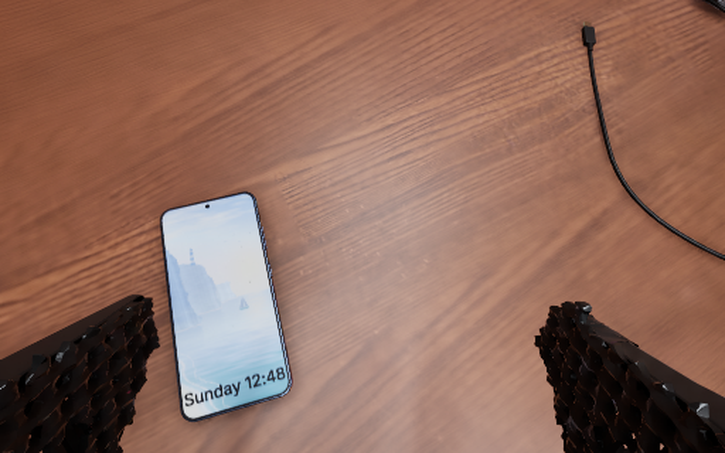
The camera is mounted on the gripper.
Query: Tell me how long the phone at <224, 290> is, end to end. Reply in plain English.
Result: In the real world, the longest dimension of the phone at <224, 290> is about 0.158 metres.
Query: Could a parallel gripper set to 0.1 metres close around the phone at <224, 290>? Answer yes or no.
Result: Yes.
